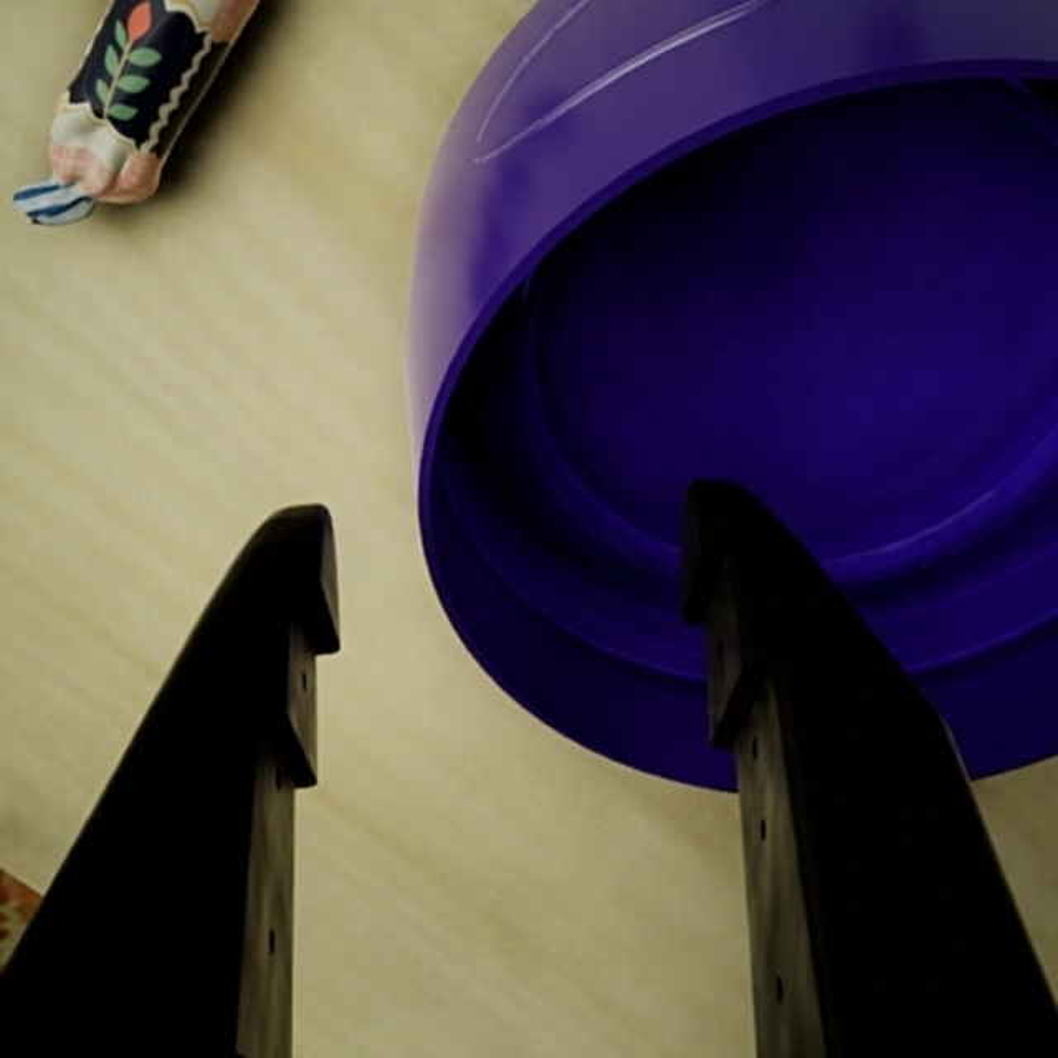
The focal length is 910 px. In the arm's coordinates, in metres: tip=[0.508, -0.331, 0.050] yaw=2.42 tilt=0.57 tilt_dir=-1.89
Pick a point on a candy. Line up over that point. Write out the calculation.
Candy: at (164, 47)
Going straight down, the gripper lands at: (537, 403)
Offset right in the image ≈ -0.045 m
Offset up in the image ≈ 0.040 m
Image right, in the arm's axes = (cos(yaw), sin(yaw)) = (cos(2.42), sin(2.42)) = (-0.751, 0.661)
Image up, in the arm's axes = (-sin(yaw), cos(yaw)) = (-0.661, -0.751)
Move = offset right · image right + offset up · image up = -0.045 · (-0.751, 0.661) + 0.040 · (-0.661, -0.751) = (0.007, -0.060) m
New position = tip + move = (0.508, -0.331) + (0.007, -0.060) = (0.515, -0.391) m
Distance to move = √(0.007² + (-0.060)²) = 0.060 m
Lined up before moving (within 0.02 m)? 0.060 ≥ 0.02, so no
